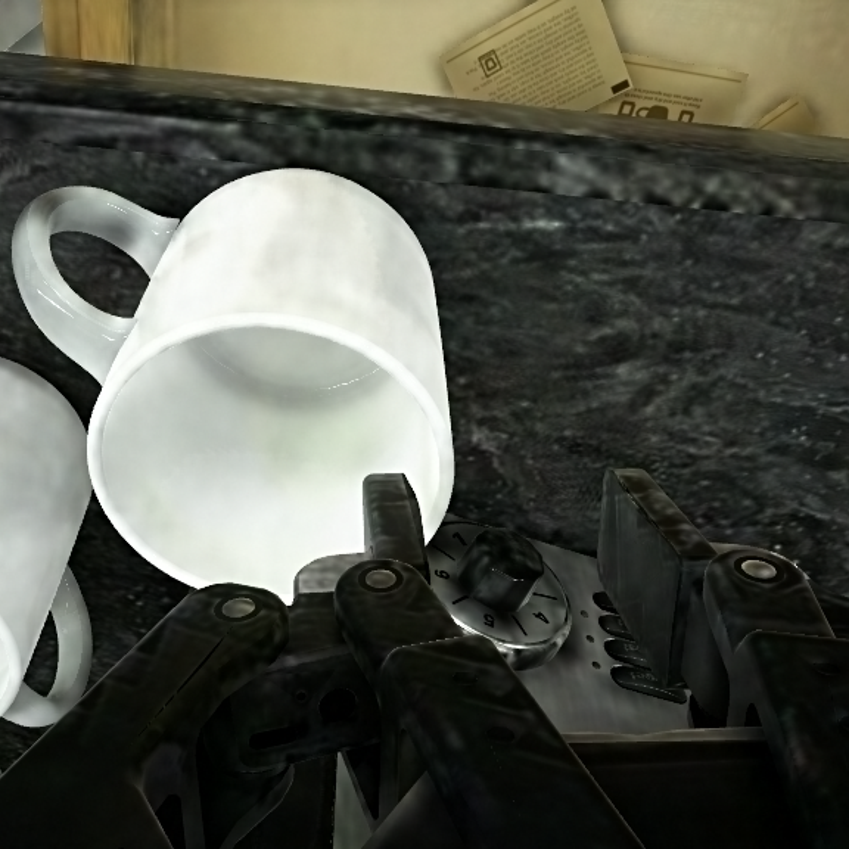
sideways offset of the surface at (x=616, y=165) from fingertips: 48 millimeters right
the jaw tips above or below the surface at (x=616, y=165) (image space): below
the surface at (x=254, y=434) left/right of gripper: left
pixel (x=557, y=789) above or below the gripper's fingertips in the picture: below
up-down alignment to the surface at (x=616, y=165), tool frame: 54 millimeters up
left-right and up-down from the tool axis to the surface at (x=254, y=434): 50 millimeters left; 19 millimeters down
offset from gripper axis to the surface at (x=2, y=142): 116 millimeters left; 60 millimeters up
